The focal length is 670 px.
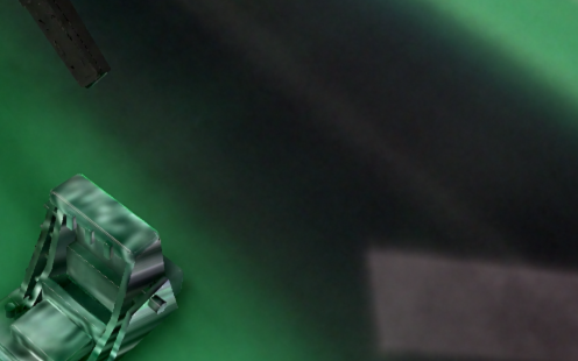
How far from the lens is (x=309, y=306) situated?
0.289m

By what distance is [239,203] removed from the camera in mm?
323

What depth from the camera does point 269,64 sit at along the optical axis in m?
0.410

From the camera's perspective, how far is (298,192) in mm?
336

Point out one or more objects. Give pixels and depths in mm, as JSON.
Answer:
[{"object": "dark green l-shaped component", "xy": [131, 289], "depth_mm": 233}]

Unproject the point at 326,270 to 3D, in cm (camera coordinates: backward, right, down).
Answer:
(-30.5, 1.7, 4.1)

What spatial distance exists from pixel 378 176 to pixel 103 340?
0.573ft

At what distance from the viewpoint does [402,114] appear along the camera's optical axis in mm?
402

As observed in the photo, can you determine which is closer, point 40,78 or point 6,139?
point 6,139

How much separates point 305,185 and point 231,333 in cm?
9.7

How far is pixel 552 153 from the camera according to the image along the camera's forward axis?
0.407 meters

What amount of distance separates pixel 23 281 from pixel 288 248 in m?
0.115

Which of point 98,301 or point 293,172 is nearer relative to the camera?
point 98,301

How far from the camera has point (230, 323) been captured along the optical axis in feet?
0.900

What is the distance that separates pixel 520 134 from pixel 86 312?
28.7 centimetres

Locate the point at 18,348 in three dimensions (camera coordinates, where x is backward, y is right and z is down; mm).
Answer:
(-243, -99, 61)

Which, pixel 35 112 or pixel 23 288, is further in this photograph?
pixel 35 112

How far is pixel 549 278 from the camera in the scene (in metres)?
0.331
